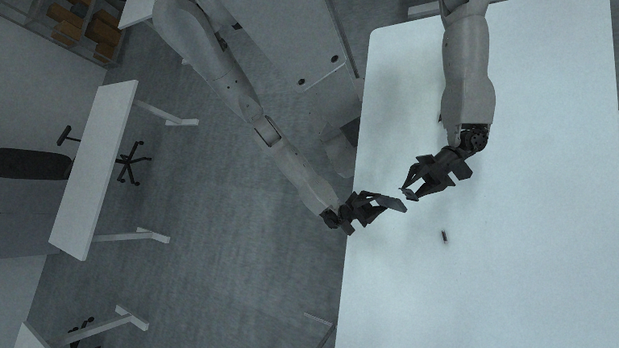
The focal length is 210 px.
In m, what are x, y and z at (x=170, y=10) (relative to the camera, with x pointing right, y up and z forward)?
(-0.306, 0.359, 0.472)

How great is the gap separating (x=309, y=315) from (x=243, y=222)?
3.169 ft

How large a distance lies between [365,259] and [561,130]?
0.718 metres

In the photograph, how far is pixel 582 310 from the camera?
55.4cm

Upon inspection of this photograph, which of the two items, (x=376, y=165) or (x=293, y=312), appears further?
(x=293, y=312)

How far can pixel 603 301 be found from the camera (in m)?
0.543

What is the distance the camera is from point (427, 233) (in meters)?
0.726

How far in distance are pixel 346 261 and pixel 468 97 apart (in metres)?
0.649

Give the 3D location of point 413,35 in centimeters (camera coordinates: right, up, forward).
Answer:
(42.6, 57.2, 88.3)

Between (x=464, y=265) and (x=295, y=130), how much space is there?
5.344 feet

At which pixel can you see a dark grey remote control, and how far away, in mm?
(389,201), 563 mm

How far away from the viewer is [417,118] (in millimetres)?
812

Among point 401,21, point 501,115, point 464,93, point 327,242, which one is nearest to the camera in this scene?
point 464,93

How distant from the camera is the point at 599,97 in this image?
619 millimetres

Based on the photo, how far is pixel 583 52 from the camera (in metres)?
0.653

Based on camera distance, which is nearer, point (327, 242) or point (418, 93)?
point (418, 93)

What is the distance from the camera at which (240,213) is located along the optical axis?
2.082 m

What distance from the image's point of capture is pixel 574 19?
67.8 cm
